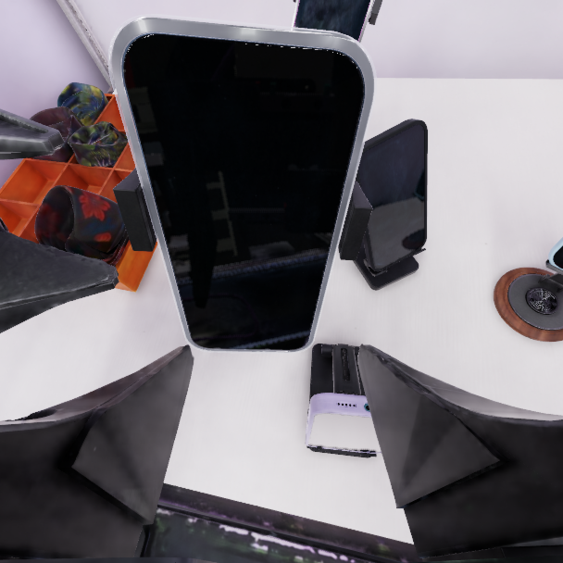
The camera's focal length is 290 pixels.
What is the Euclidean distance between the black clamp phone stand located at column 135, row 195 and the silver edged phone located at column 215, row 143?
I get 1.3 in.
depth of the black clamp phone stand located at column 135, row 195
About 3.9 in from the camera.
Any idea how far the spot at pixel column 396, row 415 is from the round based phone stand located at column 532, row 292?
About 13.9 in.
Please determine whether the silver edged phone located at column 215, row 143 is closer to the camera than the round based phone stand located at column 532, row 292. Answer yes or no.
yes
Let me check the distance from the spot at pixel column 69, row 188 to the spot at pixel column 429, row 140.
It comes to 20.7 in.
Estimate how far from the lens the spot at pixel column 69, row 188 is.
Looks like 13.5 in.
